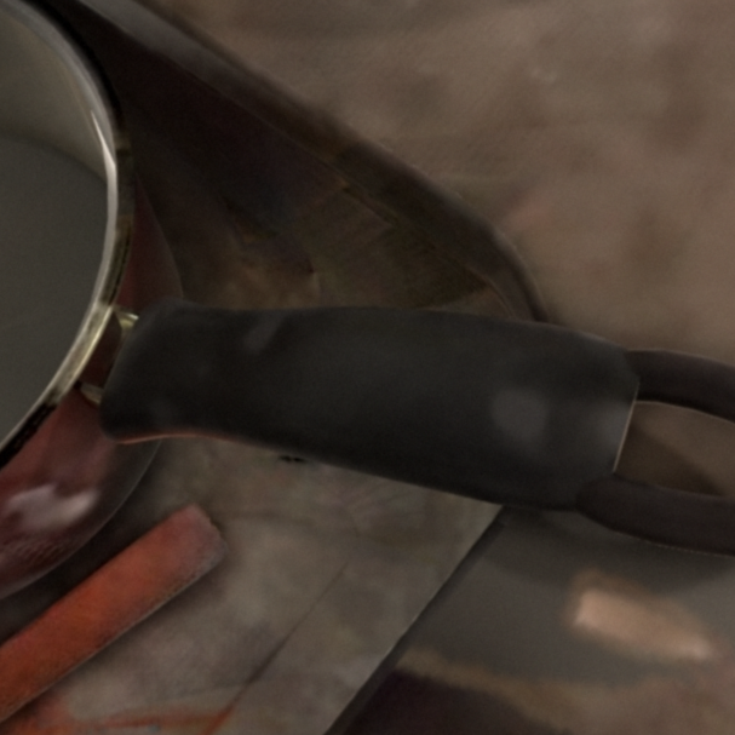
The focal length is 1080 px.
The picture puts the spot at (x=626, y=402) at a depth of 183 millimetres.
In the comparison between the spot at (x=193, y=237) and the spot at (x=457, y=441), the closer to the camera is the spot at (x=457, y=441).
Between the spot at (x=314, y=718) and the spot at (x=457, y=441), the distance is 159 millimetres.
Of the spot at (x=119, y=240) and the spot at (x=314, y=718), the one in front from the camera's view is the spot at (x=119, y=240).
